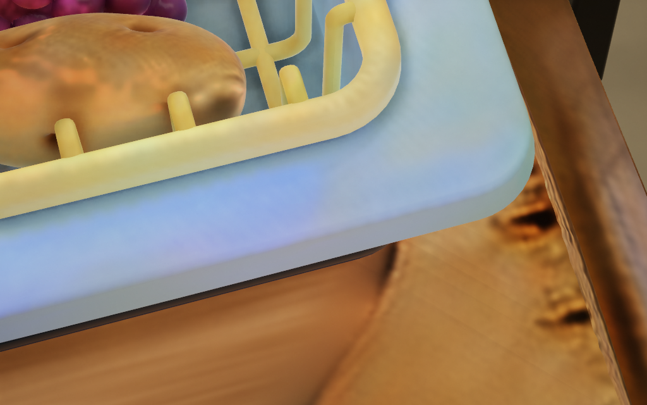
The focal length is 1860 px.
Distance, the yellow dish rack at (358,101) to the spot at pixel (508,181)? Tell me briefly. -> 37 mm or so.
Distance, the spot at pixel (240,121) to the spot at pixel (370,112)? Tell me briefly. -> 28 mm or so.
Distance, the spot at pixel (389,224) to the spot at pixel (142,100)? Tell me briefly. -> 61 mm or so.
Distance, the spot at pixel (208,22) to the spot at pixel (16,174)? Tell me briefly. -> 103 mm or so.
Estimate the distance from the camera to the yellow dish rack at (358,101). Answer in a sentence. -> It's about 399 mm away.
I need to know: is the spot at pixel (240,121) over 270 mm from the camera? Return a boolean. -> true
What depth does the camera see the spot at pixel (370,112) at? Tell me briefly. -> Depth: 401 mm.
